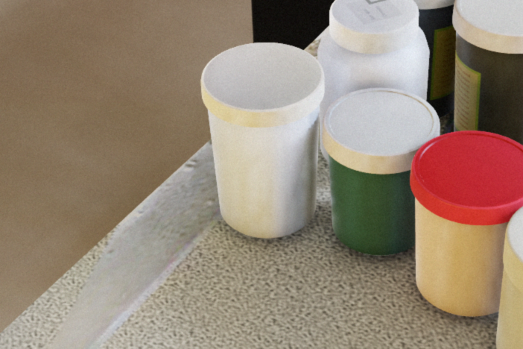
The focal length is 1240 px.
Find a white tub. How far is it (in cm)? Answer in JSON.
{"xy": [284, 115], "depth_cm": 88.7}
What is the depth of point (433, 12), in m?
0.996
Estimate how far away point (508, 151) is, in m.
0.857
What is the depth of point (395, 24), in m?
0.939
